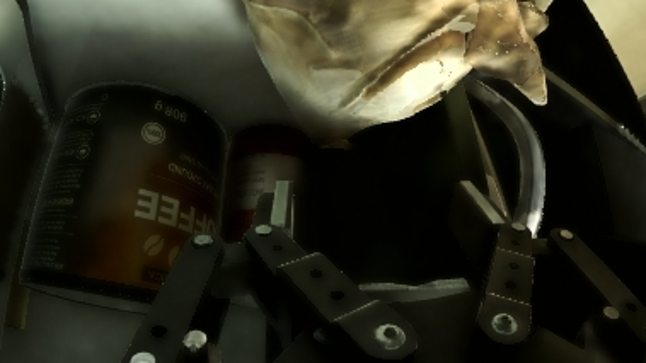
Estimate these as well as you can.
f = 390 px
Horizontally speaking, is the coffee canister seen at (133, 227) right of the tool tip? No
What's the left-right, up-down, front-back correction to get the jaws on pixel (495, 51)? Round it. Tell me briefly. It needs 7 centimeters right, 6 centimeters up and 4 centimeters forward.
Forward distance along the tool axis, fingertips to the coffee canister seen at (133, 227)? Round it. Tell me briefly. I'd say 5 centimeters.
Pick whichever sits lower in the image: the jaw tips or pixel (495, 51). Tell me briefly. The jaw tips are lower in the image.
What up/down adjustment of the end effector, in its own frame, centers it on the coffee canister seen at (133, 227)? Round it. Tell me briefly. A correction of 5 centimeters down.
